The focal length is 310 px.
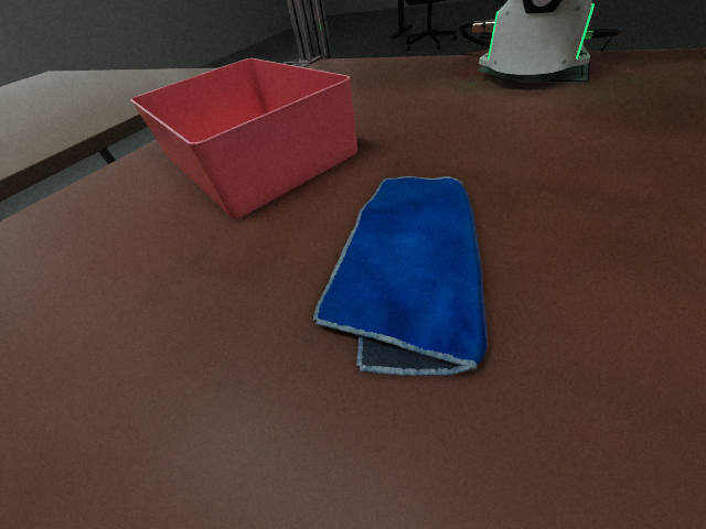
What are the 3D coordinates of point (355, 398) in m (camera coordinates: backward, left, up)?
(-0.229, -0.002, -0.100)

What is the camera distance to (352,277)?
11.71 inches

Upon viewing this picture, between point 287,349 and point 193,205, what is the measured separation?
1.011 ft

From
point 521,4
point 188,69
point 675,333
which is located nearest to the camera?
point 675,333

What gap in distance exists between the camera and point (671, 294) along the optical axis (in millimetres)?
249

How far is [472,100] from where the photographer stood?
0.571 meters

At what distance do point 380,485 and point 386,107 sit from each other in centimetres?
61.6

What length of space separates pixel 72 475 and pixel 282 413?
0.507ft

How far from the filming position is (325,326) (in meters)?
0.267

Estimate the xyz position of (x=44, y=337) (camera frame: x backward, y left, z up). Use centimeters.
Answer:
(-31.7, 31.7, -7.5)

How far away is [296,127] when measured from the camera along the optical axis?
1.309ft

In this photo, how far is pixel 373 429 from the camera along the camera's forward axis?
21.2 cm

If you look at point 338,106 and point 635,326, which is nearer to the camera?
point 635,326

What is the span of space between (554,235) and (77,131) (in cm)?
109.3

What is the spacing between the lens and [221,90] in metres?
0.597

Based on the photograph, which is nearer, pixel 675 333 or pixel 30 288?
pixel 675 333

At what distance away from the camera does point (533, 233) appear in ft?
1.043

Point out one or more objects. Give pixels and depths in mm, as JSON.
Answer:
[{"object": "blue cloth", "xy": [384, 300], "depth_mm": 268}, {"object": "pink box", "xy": [265, 111], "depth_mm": 667}]
